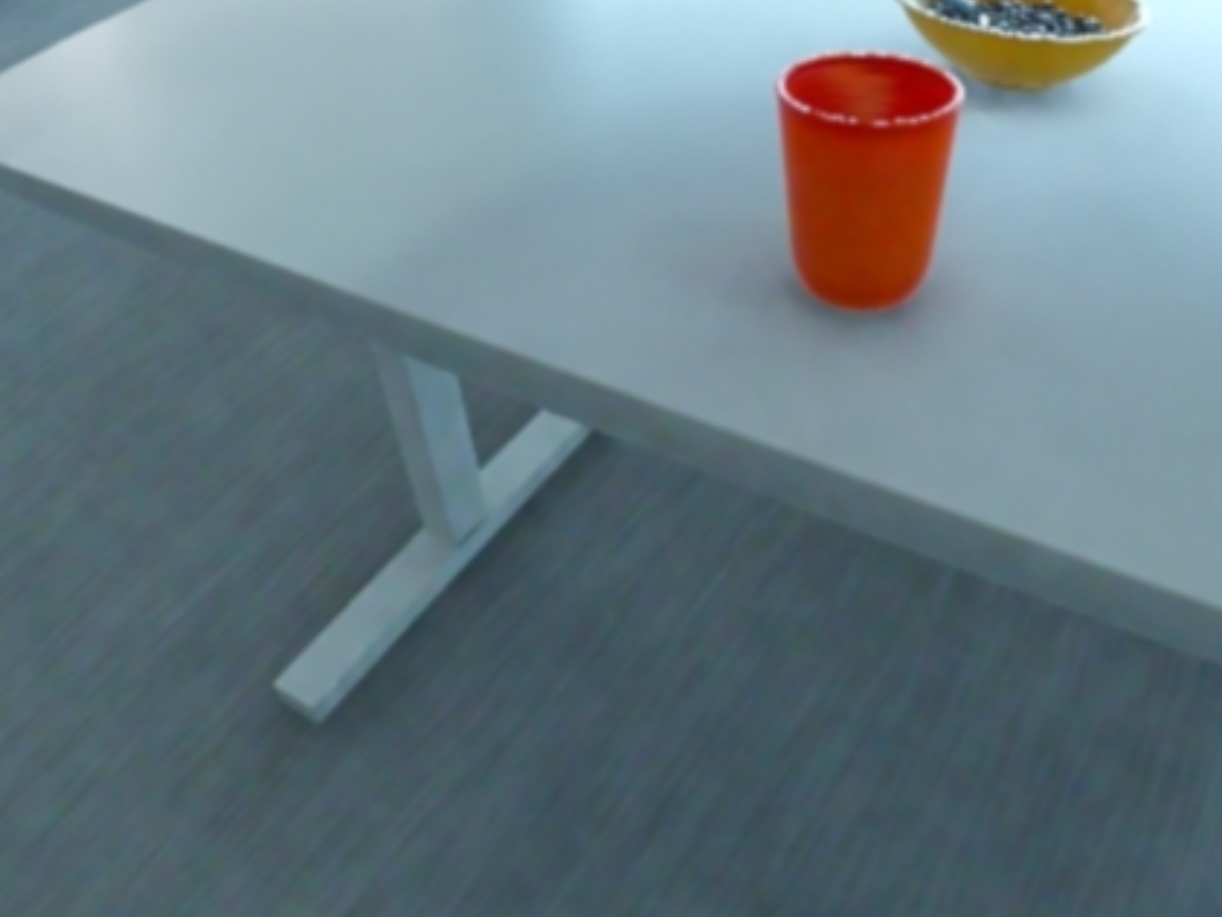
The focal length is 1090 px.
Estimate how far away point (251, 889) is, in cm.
94.7
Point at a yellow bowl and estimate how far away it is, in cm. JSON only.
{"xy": [973, 56], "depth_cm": 56.1}
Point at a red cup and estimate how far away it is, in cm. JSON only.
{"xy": [851, 178], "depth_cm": 37.9}
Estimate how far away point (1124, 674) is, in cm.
116.5
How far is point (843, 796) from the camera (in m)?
1.06
